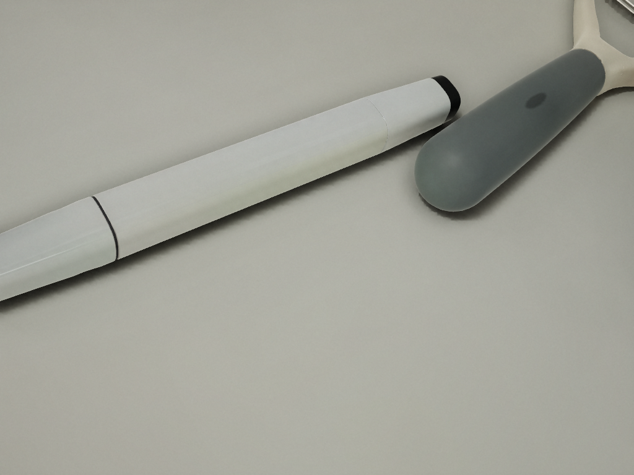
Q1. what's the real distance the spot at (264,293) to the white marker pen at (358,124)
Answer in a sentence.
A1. It comes to 5.6 centimeters.

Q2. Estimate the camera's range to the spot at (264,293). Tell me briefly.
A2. Depth: 20.9 centimeters.

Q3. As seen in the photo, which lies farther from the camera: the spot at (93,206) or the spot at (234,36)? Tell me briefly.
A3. the spot at (234,36)

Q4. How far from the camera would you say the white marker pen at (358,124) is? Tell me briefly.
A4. Depth: 22.4 centimeters.

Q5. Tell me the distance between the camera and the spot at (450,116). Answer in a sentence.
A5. It's roughly 24.5 centimeters from the lens.

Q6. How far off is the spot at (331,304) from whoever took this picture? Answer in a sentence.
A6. It's about 21.1 centimeters away.

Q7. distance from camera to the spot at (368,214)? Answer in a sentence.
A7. The depth is 22.9 centimeters.

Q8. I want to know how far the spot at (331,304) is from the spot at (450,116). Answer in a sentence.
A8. It comes to 7.5 centimeters.

